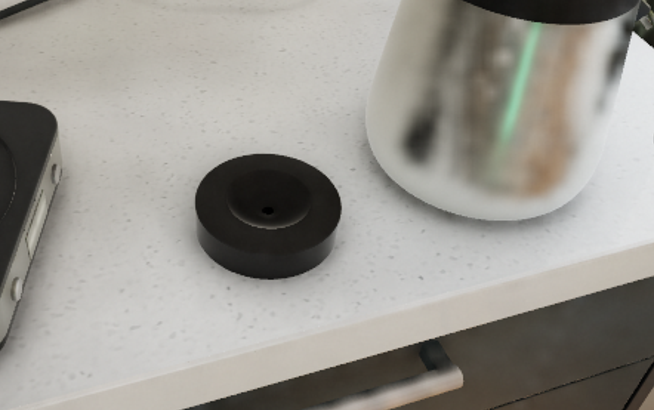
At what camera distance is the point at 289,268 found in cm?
46.9

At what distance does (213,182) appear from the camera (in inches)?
19.39

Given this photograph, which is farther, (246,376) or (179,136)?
(179,136)

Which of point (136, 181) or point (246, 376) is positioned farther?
point (136, 181)

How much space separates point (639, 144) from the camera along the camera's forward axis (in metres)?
0.604

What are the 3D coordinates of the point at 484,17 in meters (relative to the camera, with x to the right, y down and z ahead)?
(0.083, -0.099, 0.441)

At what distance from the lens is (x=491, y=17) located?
1.441ft

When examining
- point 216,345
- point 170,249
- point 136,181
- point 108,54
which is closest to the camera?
point 216,345

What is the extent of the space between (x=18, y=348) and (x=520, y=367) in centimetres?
37.2

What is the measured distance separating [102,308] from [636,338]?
1.443ft

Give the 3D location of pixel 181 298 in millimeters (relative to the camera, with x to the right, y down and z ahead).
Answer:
(-81, 52, 455)

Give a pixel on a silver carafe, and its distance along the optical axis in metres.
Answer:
(463, 42), 0.454 metres

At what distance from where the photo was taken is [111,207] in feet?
1.639

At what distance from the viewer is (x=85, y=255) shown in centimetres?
47.0

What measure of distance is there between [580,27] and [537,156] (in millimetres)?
80

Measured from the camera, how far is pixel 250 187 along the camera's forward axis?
50.0cm

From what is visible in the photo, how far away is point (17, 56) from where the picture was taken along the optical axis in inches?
23.67

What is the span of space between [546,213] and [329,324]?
17.4 cm
